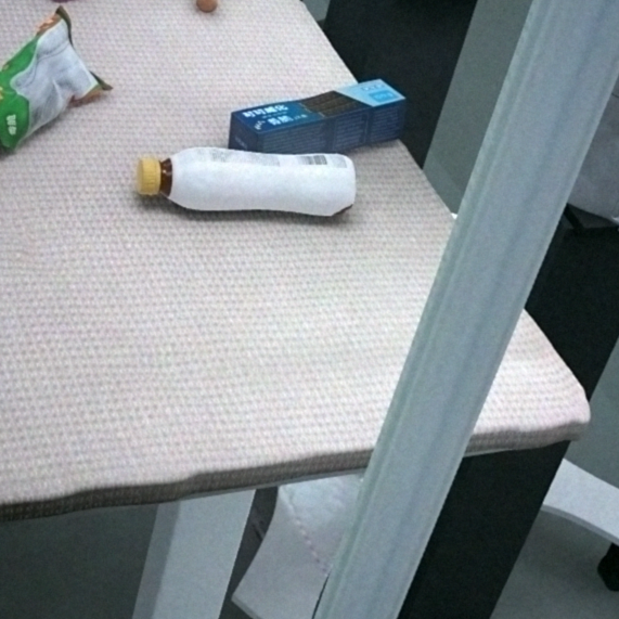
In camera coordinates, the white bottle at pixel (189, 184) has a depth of 1.6 m.
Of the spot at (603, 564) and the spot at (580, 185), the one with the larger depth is the spot at (603, 564).
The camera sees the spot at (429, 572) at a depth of 2.1 m.
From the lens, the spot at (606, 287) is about 1.8 m away.
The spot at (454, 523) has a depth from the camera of 2.0 m.
